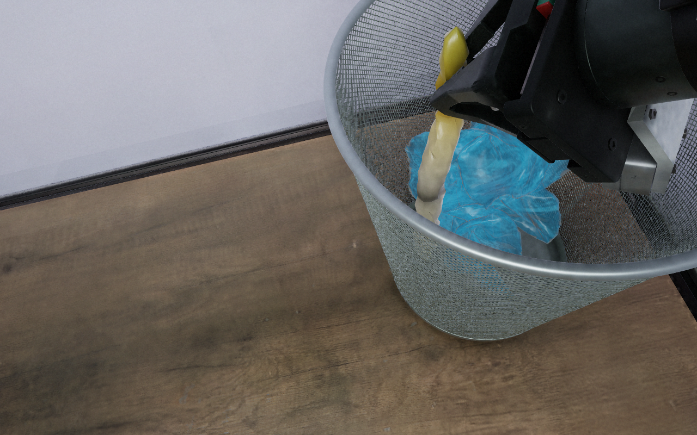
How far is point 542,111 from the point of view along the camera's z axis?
15.1 cm

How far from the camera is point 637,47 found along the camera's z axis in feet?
0.457

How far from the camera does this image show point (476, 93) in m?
0.180

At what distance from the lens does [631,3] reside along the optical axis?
0.138 metres

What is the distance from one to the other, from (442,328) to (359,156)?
0.196 meters

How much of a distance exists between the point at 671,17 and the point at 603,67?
0.084ft

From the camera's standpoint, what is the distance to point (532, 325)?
1.045ft

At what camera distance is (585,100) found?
16.3cm

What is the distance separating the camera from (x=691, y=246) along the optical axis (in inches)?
8.69

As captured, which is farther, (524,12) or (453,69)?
(453,69)

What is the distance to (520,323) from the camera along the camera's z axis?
298mm

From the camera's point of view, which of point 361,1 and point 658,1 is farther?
point 361,1

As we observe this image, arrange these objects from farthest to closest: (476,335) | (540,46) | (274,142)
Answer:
(274,142), (476,335), (540,46)

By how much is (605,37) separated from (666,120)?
0.205 feet

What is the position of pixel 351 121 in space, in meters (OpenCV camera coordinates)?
(0.002, -0.065, 0.284)

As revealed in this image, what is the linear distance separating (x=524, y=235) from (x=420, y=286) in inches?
8.21

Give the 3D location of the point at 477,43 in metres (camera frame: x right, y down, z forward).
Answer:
(0.069, -0.093, 0.223)

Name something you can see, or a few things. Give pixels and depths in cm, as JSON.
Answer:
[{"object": "grey mesh trash bin", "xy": [548, 264], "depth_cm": 16.5}]
